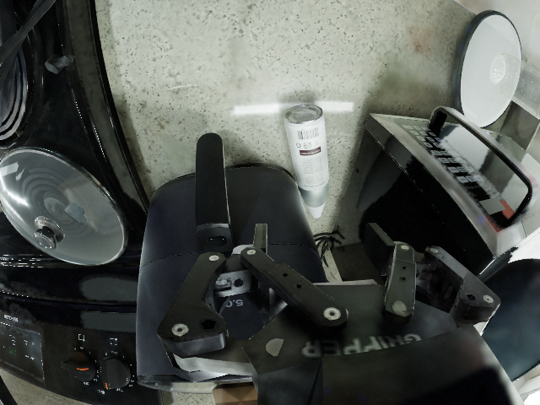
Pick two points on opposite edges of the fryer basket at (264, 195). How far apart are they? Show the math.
Physical size ≈ 22.3 cm
Edge pixels: (150, 204), (298, 190)
Size in the image = sqrt((298 - 150)^2 + (204 - 190)^2) = 149 px
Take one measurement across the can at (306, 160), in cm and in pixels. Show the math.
Physical size ≈ 5.0 cm
Edge pixels: (292, 163), (327, 158)
Size in the image = sqrt((327 - 292)^2 + (163 - 158)^2) = 35 px
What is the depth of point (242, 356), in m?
0.065
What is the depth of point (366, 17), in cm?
22.2
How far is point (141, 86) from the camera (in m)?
0.244
